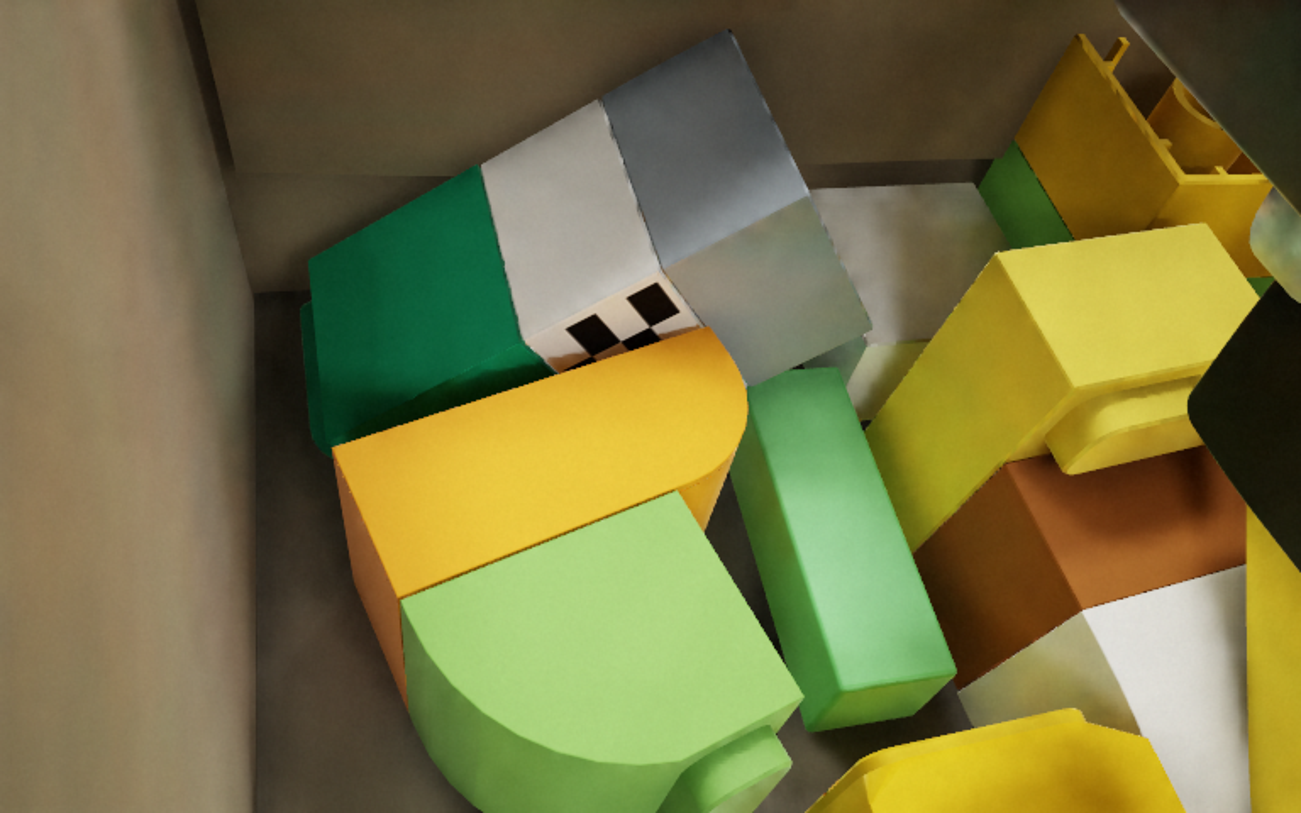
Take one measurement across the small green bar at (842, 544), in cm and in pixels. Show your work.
Real span ~ 2.1 cm
Edges: (759, 570), (901, 527)
Span in the image = sqrt((901 - 759)**2 + (570 - 527)**2) = 148 px
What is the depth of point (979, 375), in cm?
12.4
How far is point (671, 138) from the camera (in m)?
0.128
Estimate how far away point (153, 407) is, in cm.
8.9
